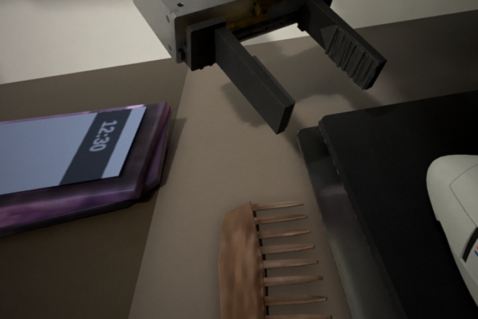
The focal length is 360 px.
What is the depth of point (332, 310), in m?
0.206
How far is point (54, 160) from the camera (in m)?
0.324
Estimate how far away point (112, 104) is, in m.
0.465
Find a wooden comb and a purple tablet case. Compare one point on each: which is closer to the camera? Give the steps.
Wooden comb: pixel (244, 241), depth ≈ 24.7 cm
Purple tablet case: pixel (0, 226), depth ≈ 29.1 cm
Depths: 24.7 < 29.1
Closer to the camera: wooden comb
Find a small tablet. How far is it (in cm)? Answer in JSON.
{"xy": [46, 171], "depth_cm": 31.4}
